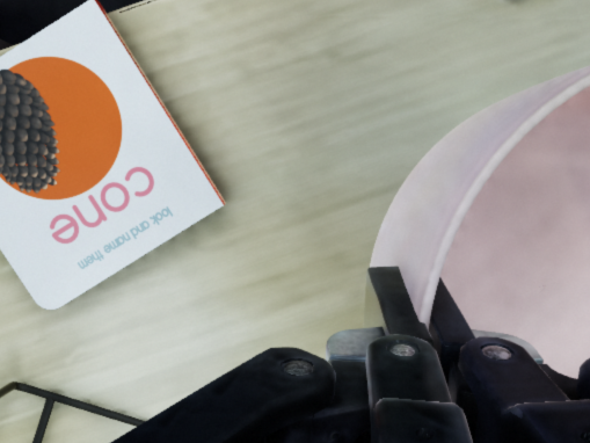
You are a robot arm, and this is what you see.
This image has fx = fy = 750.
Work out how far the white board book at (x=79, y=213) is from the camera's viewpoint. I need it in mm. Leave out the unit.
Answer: 312
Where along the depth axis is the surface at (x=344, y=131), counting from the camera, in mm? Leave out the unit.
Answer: 328
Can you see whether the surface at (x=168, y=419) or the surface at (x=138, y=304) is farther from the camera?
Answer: surface at (x=138, y=304)
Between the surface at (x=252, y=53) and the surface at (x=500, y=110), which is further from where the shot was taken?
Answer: surface at (x=252, y=53)
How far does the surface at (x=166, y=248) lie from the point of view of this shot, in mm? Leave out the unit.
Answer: 328
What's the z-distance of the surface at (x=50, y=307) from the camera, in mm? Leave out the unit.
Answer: 314
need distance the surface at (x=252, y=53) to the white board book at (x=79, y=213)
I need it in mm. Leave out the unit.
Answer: 100
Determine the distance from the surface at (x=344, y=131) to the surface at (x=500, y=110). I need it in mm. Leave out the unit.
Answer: 161
